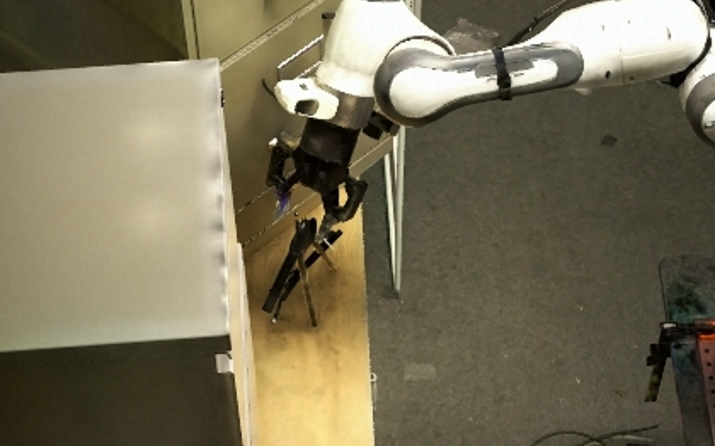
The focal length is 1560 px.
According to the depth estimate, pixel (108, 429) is 5.3 ft from the camera.
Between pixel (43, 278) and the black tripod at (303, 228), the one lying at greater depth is the black tripod at (303, 228).
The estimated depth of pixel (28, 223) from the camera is 5.2 ft.
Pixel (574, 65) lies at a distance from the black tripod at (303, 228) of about 1.5 ft.
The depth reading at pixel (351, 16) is 6.6 ft.
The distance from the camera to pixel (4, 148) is 5.4 ft.
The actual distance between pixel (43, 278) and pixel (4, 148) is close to 0.6 ft.
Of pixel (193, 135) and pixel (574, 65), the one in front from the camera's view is pixel (193, 135).
